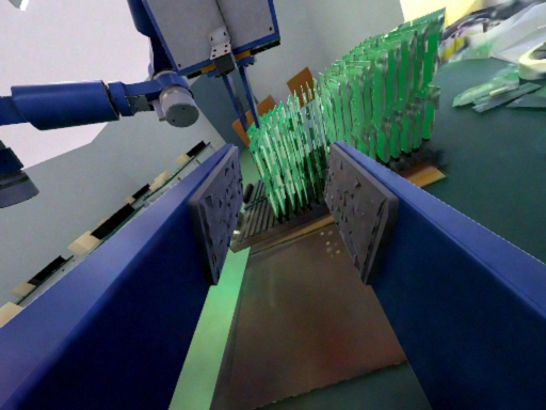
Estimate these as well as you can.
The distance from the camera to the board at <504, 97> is 0.321m.
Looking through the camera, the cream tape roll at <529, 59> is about 0.325m away.
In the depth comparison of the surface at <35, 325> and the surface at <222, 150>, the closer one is the surface at <35, 325>.
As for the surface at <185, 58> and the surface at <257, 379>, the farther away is the surface at <185, 58>.
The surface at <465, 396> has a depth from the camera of 0.026m.
